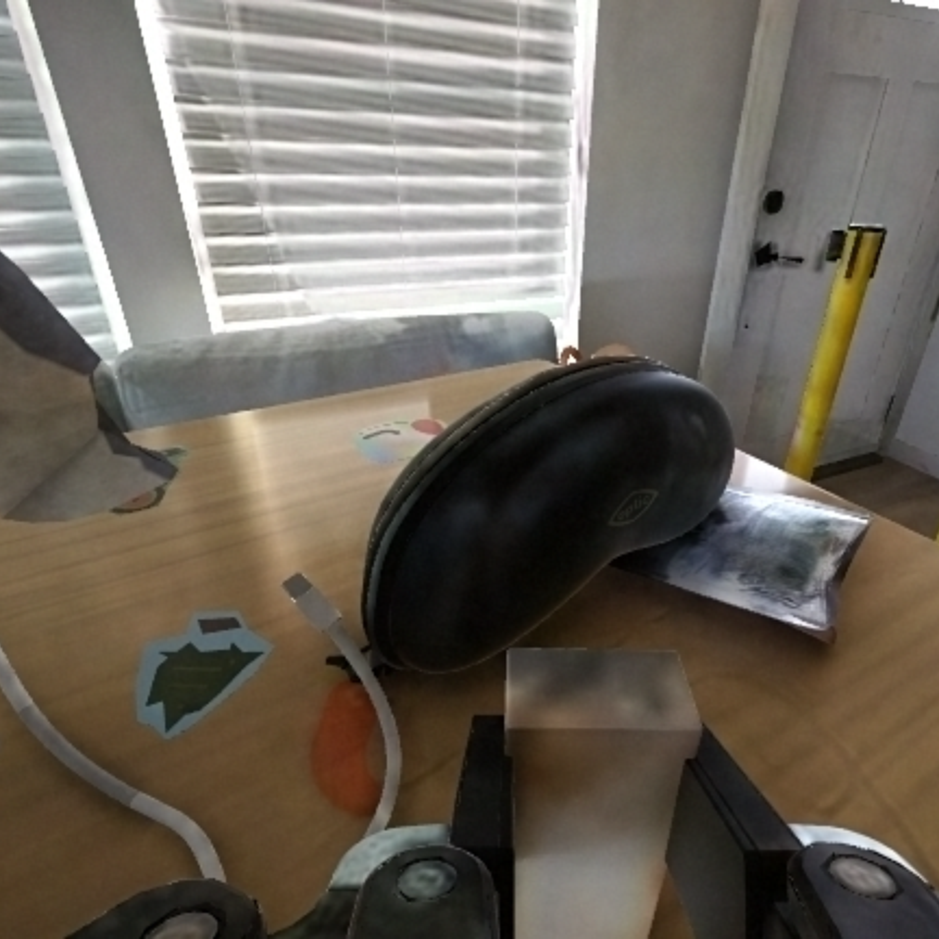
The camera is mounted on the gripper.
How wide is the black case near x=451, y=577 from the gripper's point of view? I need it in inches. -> About 2.6 in
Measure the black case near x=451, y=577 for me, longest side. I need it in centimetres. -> About 13.6 cm
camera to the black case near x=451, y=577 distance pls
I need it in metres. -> About 0.156 m
